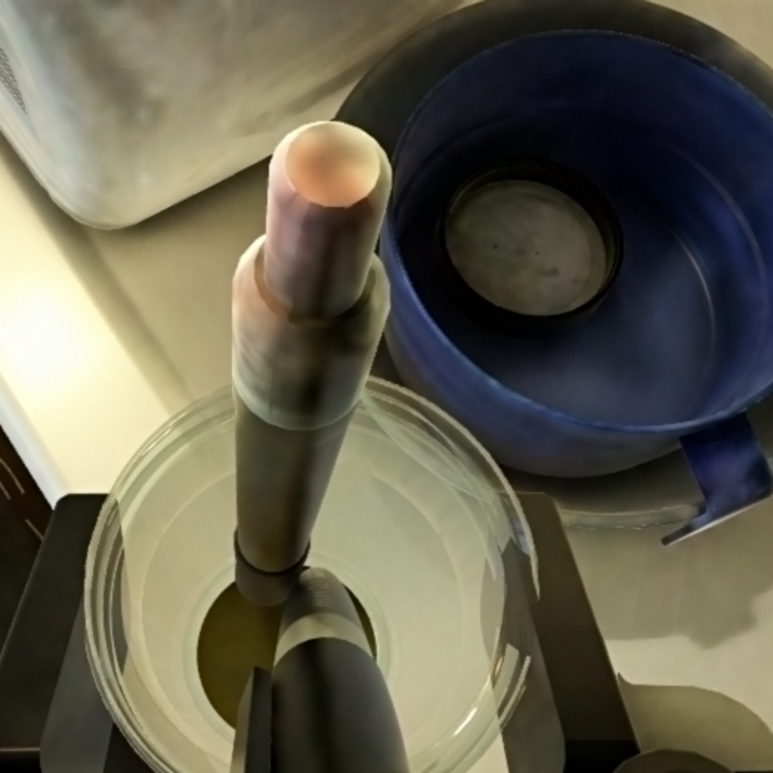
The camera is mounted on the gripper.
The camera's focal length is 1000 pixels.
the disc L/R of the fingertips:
right
